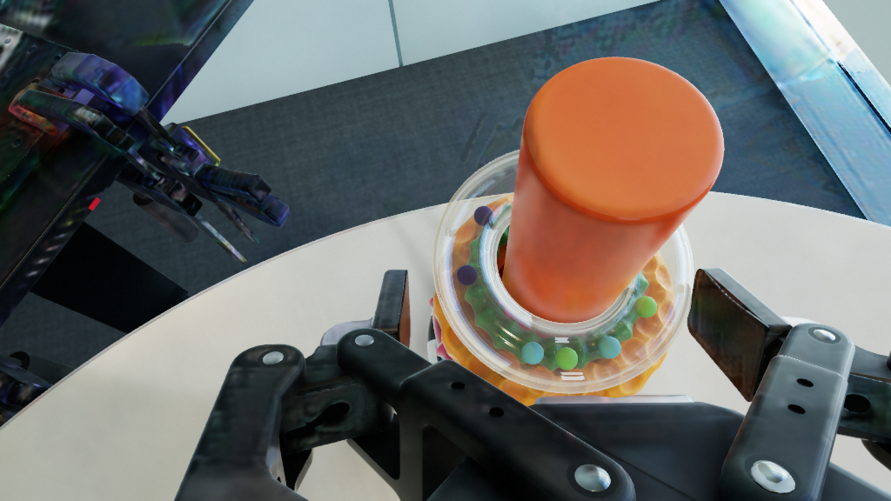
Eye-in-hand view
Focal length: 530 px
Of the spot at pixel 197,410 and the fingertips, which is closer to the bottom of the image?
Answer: The spot at pixel 197,410 is closer to the bottom edge than the fingertips.
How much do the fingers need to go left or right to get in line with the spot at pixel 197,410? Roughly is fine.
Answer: Estimate: 6 in to the left.
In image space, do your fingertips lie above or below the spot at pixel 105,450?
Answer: In the picture, the fingertips are above the spot at pixel 105,450.
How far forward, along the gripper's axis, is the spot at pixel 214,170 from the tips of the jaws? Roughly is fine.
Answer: The spot at pixel 214,170: 11 in.
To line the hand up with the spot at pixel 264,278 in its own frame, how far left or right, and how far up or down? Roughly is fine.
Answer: The gripper should go 5 in to the left and 2 in down.
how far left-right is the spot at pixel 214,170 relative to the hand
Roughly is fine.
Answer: Something like 9 in to the left.
